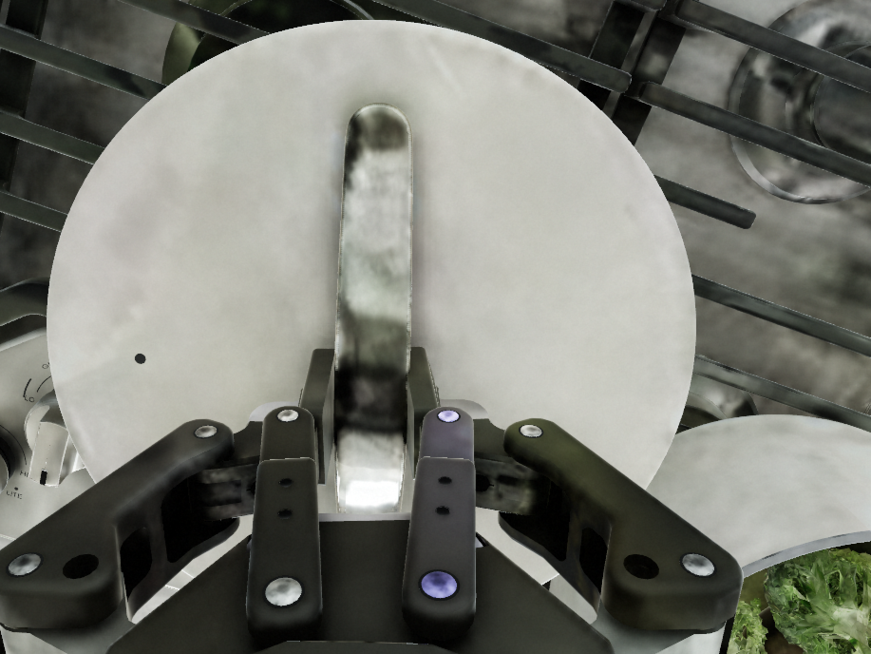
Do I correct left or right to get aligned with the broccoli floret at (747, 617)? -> Right.
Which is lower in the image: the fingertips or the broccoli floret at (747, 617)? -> The broccoli floret at (747, 617).
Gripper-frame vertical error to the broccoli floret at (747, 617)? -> Down 5.7 inches.
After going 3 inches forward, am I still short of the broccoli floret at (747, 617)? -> No.
